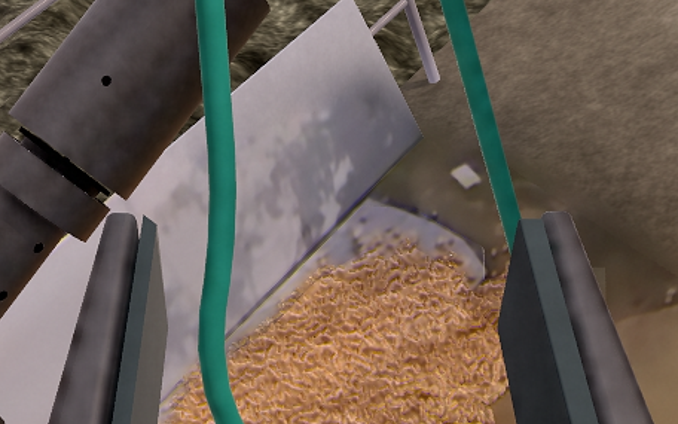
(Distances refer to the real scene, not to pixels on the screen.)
Going straight from pixel x=638, y=418 to pixel x=234, y=423 covers twelve centimetres.
The segment joining pixel x=133, y=64 and pixel x=226, y=112 has a length of twenty-six centimetres.
Along the camera's viewing axis, pixel x=226, y=112 is twenty centimetres out.
The camera is separated from pixel x=638, y=418 by eleven centimetres.
Pixel x=113, y=412 lies at a distance from pixel x=543, y=362 of about five centimetres.
